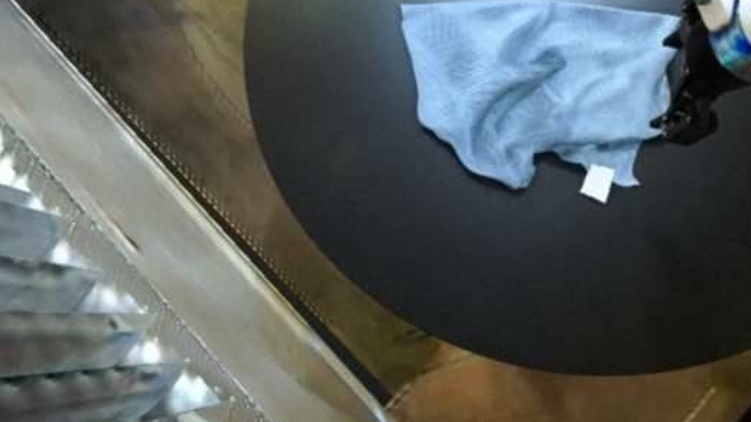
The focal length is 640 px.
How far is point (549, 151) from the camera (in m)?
0.933
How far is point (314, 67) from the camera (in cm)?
101.6
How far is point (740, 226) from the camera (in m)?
0.872
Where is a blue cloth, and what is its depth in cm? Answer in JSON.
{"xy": [556, 101], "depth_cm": 91.8}
